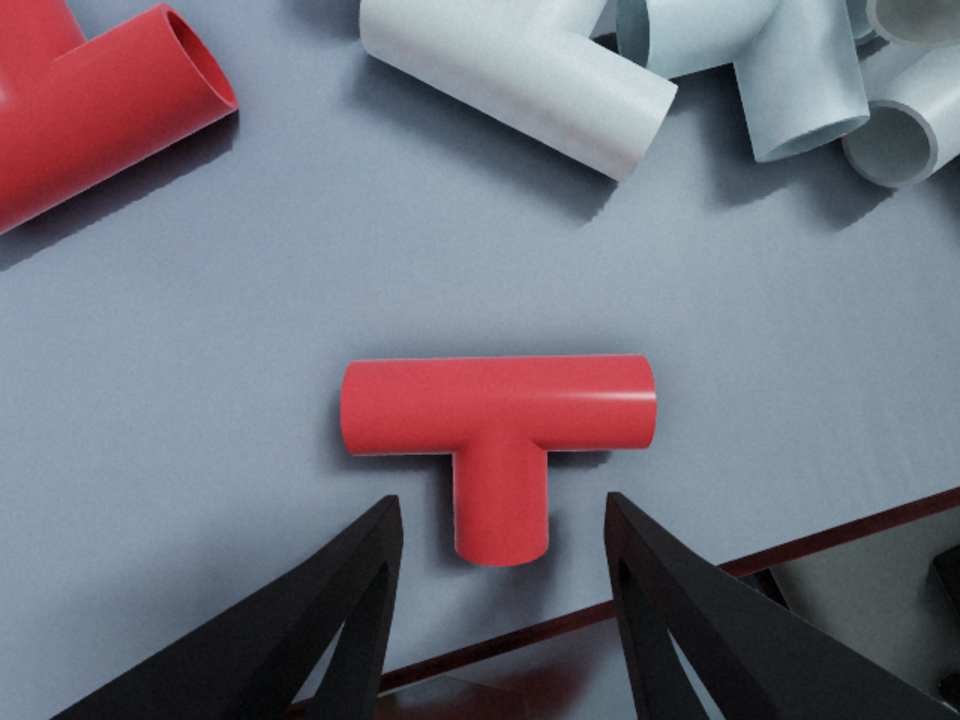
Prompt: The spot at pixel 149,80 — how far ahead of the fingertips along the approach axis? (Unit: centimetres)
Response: 3.3

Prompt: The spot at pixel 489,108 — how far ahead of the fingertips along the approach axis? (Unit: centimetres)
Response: 4.1

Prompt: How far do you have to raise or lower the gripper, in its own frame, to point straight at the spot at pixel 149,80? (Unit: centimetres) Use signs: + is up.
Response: 9.4

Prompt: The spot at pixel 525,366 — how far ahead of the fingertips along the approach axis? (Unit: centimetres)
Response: 1.3

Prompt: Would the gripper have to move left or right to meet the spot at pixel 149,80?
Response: left

